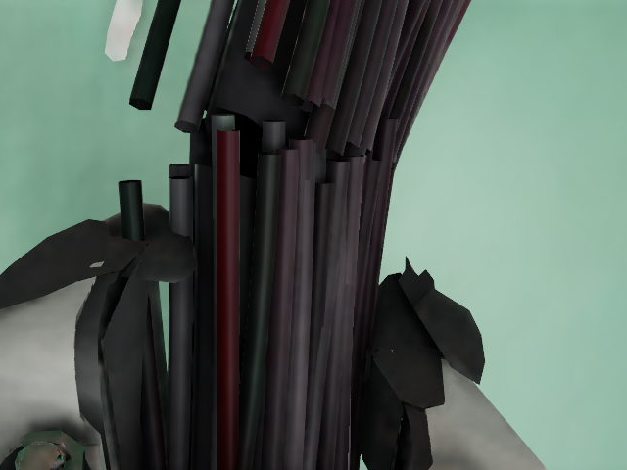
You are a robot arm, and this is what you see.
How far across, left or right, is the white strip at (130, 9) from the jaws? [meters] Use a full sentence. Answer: The horizontal offset in the image from the tool tip to the white strip at (130, 9) is 0.035 meters left.
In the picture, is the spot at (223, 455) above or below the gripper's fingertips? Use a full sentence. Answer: The spot at (223, 455) appears below the gripper's fingertips in the picture.
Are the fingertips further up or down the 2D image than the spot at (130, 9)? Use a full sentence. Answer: In the 2D image, the fingertips appear further down.
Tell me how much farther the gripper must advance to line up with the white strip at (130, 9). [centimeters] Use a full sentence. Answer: Along the gripper's pointing direction, the white strip at (130, 9) lies ahead of the fingertips by 9.7 centimeters.
